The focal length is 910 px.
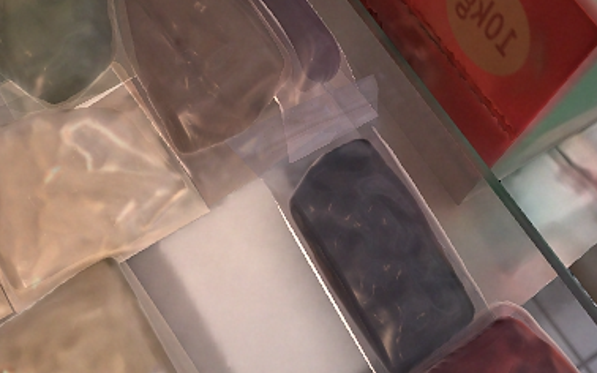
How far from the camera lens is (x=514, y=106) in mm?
509

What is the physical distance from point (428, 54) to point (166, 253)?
0.201 meters

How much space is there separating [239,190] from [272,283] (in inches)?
2.19

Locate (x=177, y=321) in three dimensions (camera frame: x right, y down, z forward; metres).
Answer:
(-0.064, 0.071, 0.482)

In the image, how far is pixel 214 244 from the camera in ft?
1.637

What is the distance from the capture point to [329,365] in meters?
0.485

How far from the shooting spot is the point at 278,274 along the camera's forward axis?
498mm

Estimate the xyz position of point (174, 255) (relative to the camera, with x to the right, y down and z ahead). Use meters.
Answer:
(-0.068, 0.037, 0.494)

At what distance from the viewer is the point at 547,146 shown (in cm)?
63.1

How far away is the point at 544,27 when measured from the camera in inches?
17.75

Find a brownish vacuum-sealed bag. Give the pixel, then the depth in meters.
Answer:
(196, 78), 0.480 meters

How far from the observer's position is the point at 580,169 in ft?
2.142

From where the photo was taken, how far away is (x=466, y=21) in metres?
0.505
